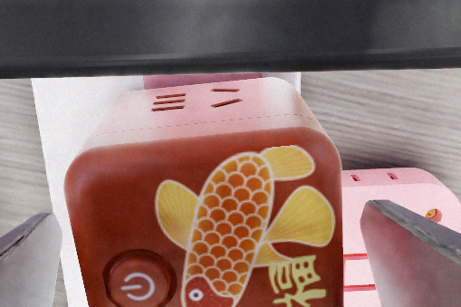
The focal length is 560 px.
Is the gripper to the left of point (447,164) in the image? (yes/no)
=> Yes.
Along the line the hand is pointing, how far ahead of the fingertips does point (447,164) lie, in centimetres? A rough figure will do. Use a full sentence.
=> In the gripper's forward direction, the gap from the tips to point (447,164) measures 4 cm.
